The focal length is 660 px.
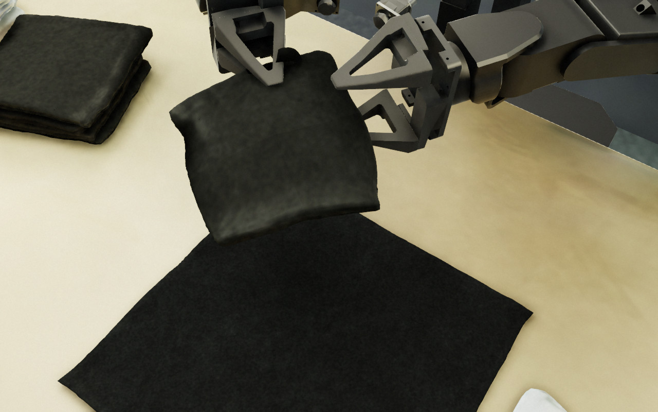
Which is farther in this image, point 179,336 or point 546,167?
point 546,167

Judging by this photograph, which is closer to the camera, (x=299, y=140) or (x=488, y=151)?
(x=299, y=140)

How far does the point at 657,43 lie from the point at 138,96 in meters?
0.581

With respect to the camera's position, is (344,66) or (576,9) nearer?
(344,66)

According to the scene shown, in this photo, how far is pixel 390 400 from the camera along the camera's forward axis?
22.59 inches

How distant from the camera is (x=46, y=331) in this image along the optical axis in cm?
61.1

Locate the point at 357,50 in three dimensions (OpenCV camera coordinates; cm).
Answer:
(3.8, -20.7, 87.6)

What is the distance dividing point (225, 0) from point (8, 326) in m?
0.364

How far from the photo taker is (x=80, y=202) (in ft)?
2.318

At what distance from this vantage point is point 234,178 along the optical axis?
21.40 inches

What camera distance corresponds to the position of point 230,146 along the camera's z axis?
559 mm

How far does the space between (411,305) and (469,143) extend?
23.5cm

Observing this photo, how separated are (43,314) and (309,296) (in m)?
0.252

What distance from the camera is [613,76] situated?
65.4 centimetres

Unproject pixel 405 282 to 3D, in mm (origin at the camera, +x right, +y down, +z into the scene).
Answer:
(76, 76, 649)

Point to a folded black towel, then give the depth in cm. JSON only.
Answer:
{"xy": [325, 149], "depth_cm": 55.1}

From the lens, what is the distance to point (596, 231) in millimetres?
697

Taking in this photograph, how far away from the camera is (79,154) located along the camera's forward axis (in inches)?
29.49
